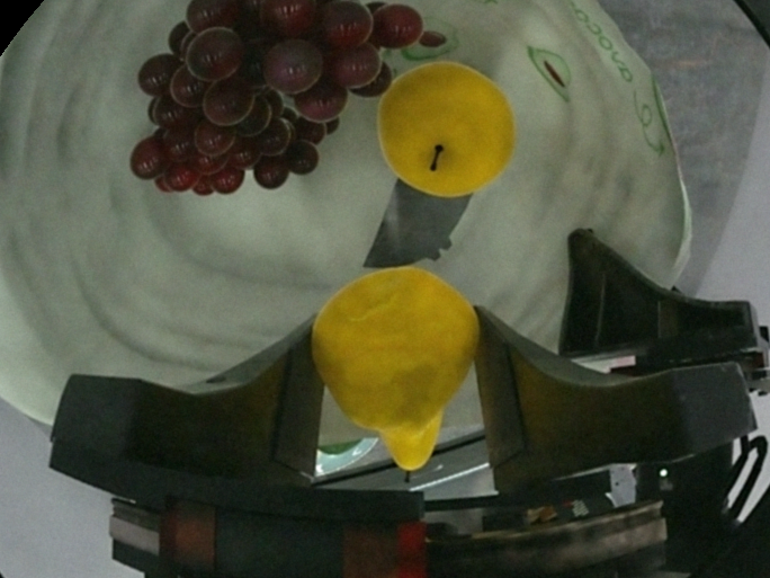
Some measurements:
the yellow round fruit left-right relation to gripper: right
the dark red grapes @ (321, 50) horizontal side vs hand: left
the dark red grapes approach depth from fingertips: 4cm
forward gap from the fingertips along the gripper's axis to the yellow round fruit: 6cm
